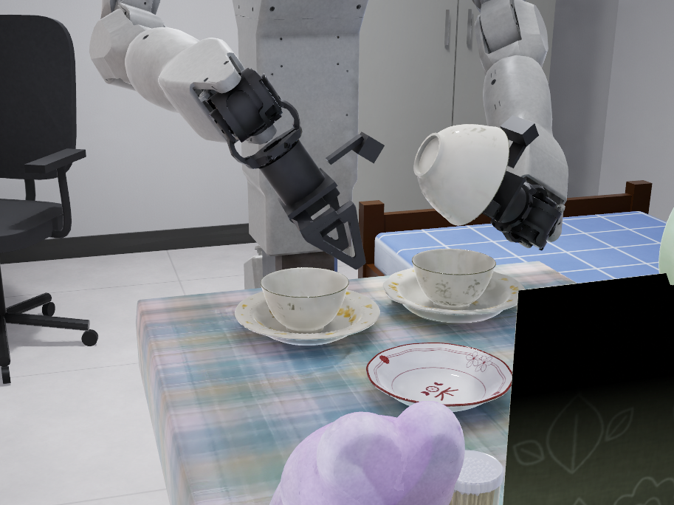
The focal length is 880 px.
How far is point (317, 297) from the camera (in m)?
1.244
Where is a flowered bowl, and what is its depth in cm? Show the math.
Location: (448, 155)
Opposite edges: (429, 203), (496, 127)
Span in the image = √((496 - 429)² + (203 - 127)²) = 101 px
Physical span ≈ 12.1 cm
Depth = focal length · physical span / span in the image = 880 · 12.1 / 101 = 105.4 cm
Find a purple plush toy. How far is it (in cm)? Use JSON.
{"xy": [367, 496], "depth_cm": 67.9}
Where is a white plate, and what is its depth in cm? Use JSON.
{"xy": [460, 390], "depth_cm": 112.6}
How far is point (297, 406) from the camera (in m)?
1.102
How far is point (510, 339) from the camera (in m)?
1.291
